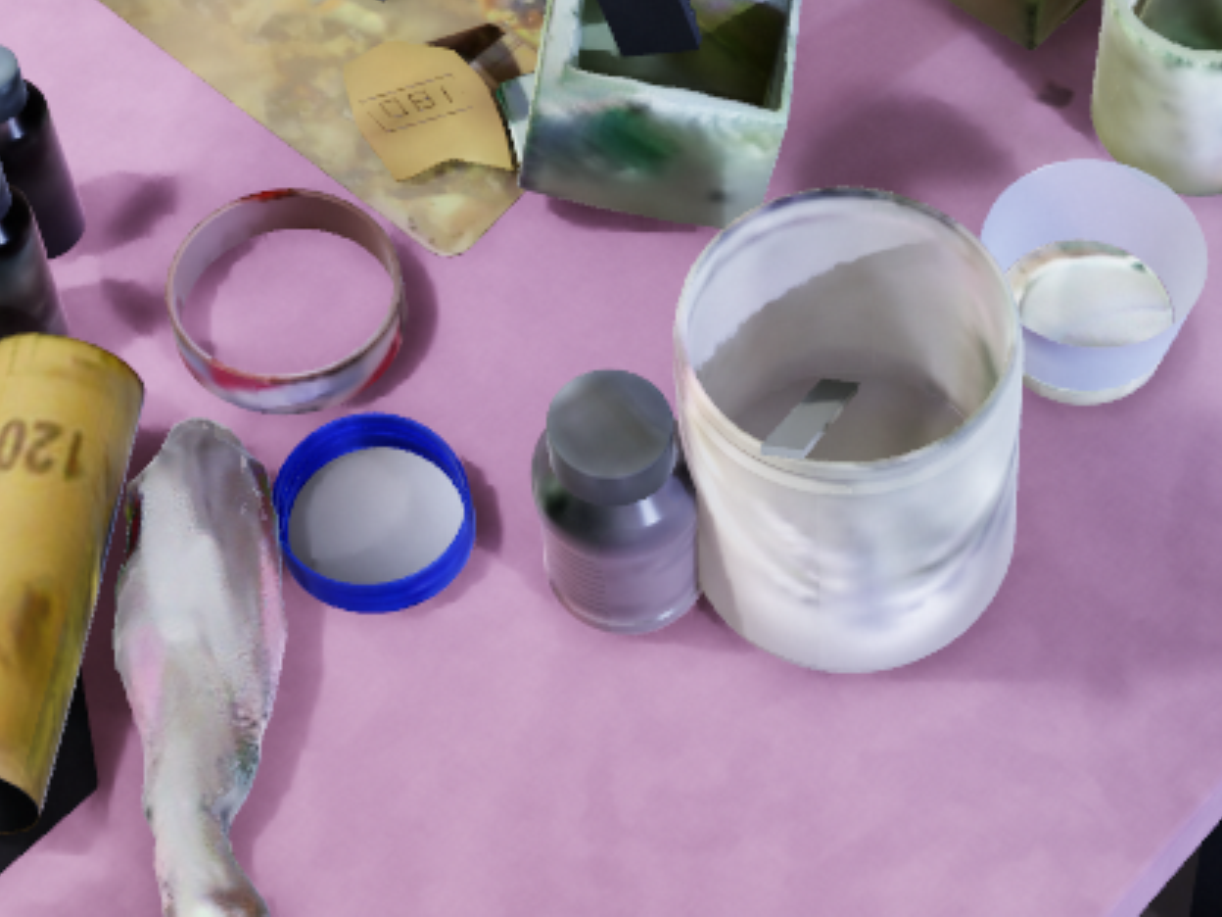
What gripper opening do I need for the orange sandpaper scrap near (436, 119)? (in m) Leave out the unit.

0.05

